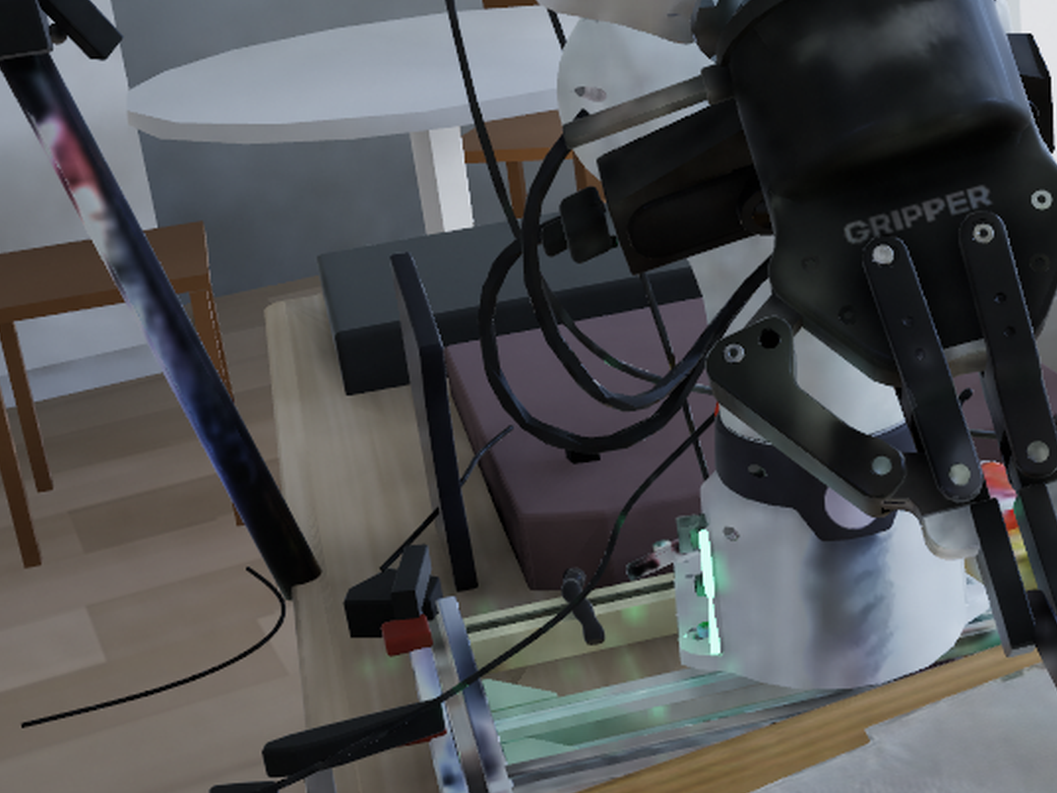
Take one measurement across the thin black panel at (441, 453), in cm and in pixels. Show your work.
Physical size ≈ 24.4 cm
Edges: (407, 252), (464, 589)
Size in pixels = √((464 - 407)² + (589 - 252)²) = 342 px
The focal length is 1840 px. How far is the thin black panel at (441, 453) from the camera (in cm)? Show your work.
Depth = focal length · physical size / size in pixels = 1840 · 24.4 / 342 = 131.3 cm
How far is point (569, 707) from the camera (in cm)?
107.1
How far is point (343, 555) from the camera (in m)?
1.36
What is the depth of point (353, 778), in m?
1.07
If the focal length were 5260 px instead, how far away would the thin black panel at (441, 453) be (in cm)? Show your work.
Depth = focal length · physical size / size in pixels = 5260 · 24.4 / 342 = 375.3 cm
